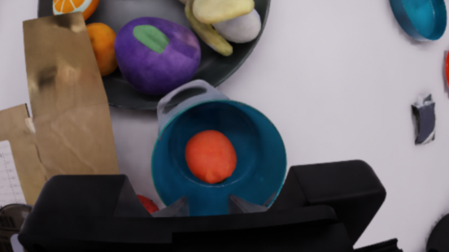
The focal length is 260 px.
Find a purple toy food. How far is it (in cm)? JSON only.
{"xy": [144, 49], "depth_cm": 20.1}
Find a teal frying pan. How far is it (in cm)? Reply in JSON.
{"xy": [427, 10], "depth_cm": 26.5}
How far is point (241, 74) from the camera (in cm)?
27.9
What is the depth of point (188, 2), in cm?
21.7
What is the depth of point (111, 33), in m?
0.23
